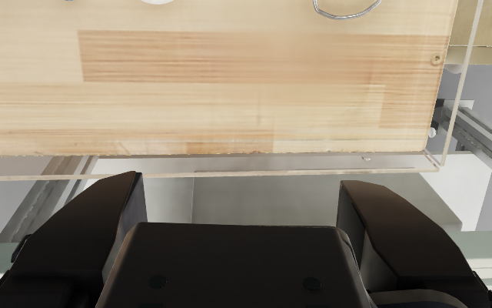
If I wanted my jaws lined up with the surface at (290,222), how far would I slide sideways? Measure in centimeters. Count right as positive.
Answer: +5.6
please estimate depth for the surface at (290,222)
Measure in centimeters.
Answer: 56.4
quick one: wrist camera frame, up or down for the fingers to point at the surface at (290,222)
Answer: down
